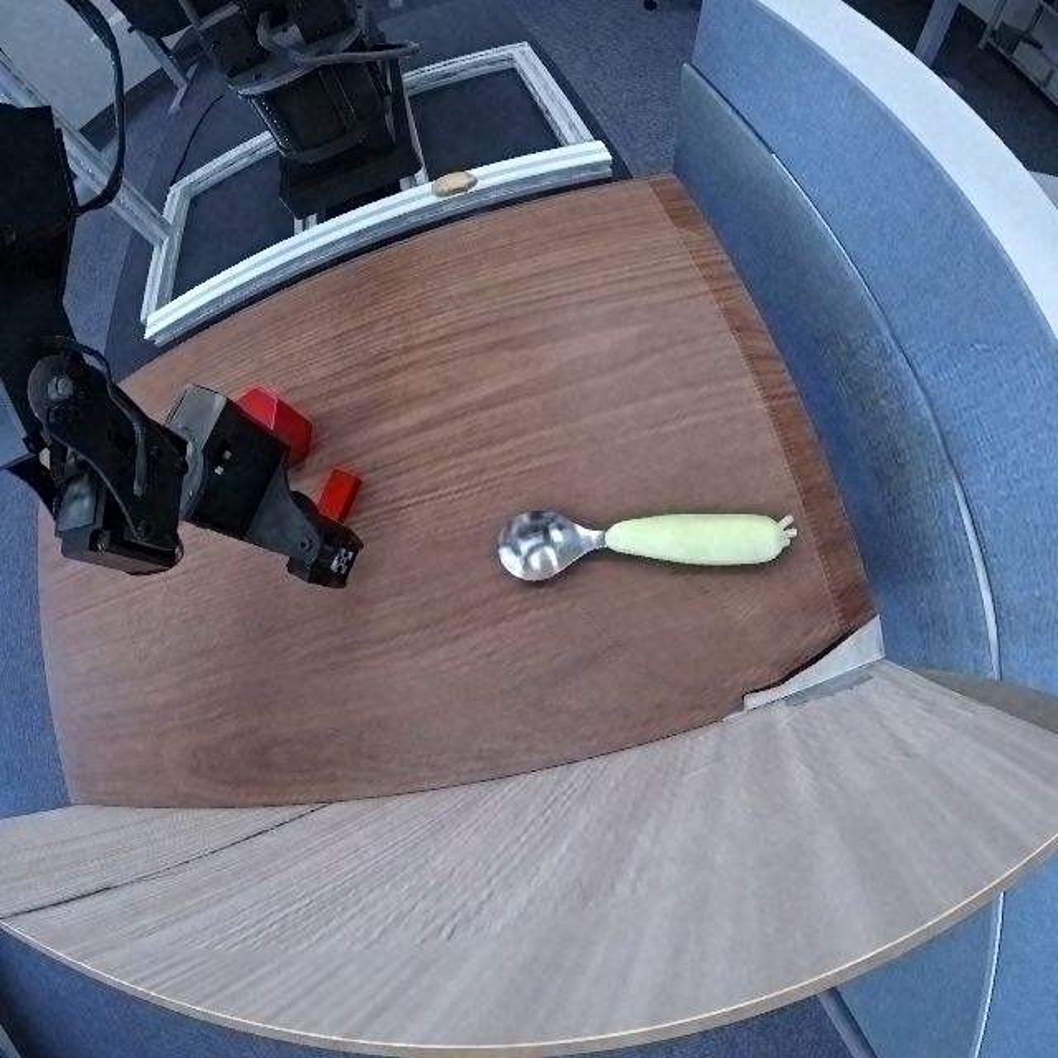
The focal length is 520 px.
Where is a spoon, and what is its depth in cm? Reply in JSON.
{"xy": [713, 543], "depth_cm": 23.4}
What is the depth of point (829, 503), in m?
0.243
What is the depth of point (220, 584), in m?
0.278
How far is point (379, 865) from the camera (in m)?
0.145
